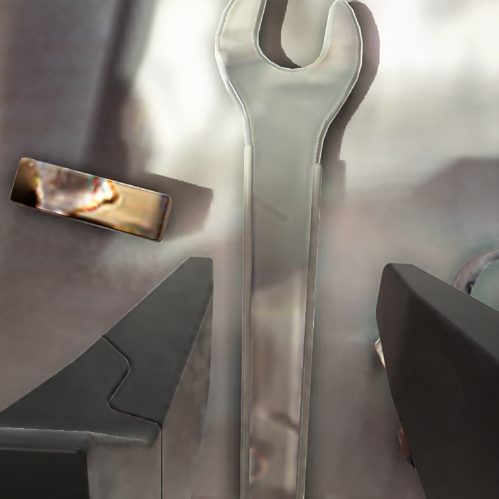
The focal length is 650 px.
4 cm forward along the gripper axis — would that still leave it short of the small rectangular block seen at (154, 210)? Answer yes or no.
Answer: no
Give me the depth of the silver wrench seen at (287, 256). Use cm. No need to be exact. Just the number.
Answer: 12
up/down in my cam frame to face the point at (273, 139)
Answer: up
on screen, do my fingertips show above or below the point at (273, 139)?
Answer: below
